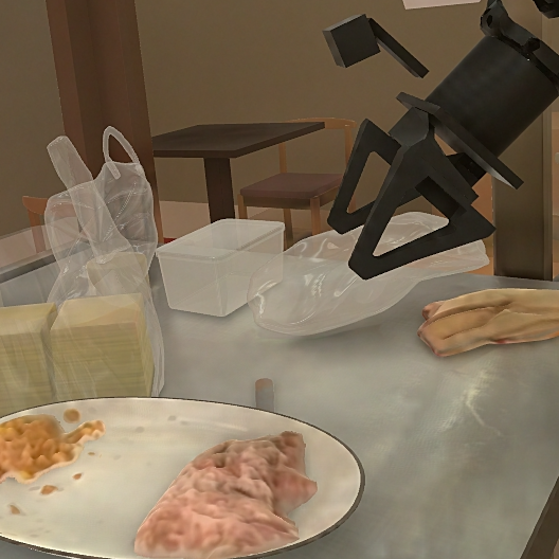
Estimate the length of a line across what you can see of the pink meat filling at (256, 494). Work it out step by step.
Real span ≈ 11.4 cm
Endpoints: (149, 511), (316, 485)
Span in pixels = √((316 - 149)² + (511 - 485)²) = 169 px
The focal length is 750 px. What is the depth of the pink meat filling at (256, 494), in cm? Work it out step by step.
Distance from the camera = focal length × real span / span in pixels = 750 × 11.4 / 169 = 50.6 cm
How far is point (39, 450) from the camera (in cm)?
60.0
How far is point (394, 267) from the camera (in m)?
0.440
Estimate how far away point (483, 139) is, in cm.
44.3
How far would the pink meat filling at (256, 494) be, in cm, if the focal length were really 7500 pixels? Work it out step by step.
Distance from the camera = focal length × real span / span in pixels = 7500 × 11.4 / 169 = 505.9 cm
